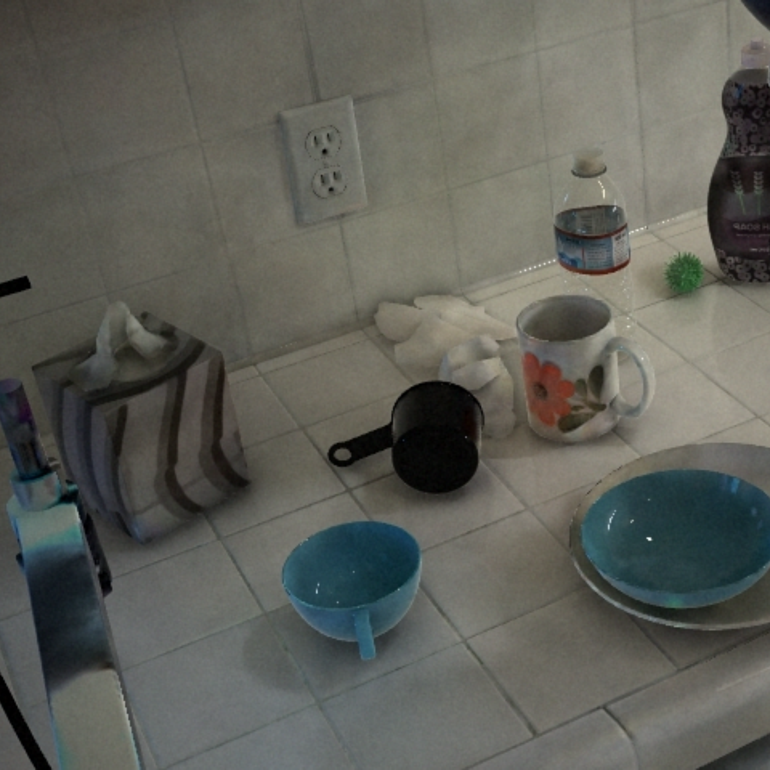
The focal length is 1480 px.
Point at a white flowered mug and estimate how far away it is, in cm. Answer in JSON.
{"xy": [563, 406], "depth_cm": 124.1}
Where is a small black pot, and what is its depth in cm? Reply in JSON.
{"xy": [427, 427], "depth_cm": 117.6}
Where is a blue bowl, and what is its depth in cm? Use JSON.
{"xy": [706, 539], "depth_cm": 110.3}
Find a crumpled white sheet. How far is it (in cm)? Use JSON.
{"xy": [488, 380], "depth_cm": 132.2}
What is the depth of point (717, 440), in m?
1.246
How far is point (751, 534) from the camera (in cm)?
108.7
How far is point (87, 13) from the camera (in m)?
1.215
